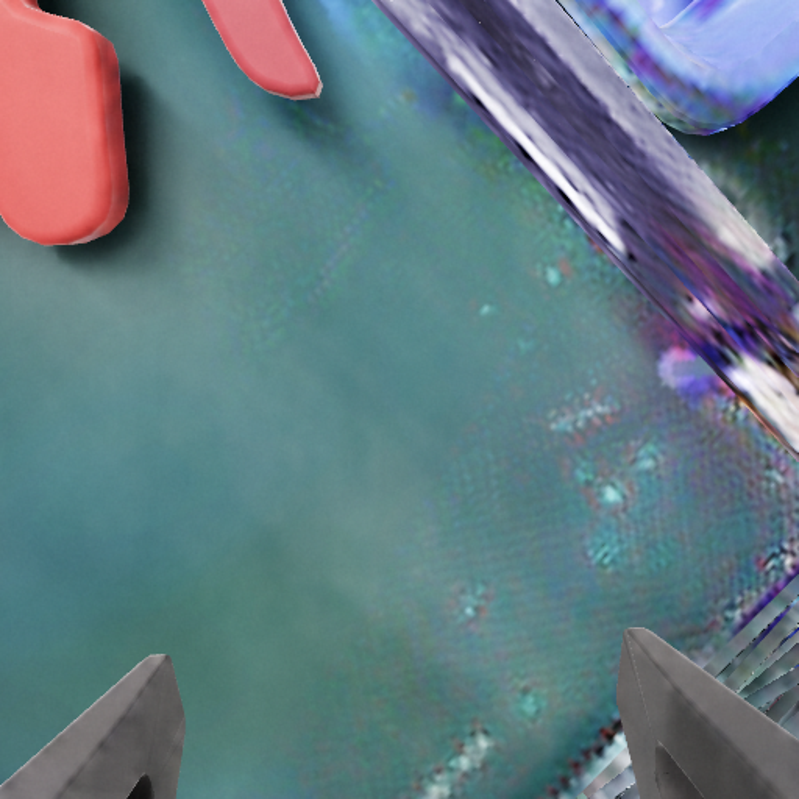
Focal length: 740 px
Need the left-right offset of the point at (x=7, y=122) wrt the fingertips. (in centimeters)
left by 9.6
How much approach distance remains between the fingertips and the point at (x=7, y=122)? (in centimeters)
12.7
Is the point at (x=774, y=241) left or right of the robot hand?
right
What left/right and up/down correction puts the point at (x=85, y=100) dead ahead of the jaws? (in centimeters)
left by 7.6 / up by 6.8
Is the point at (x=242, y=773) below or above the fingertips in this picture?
below
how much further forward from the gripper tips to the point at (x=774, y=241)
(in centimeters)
17.3
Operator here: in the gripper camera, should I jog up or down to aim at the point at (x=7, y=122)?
up
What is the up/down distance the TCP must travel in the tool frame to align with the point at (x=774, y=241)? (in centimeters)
up by 1.9
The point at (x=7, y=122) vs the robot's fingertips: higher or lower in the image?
higher
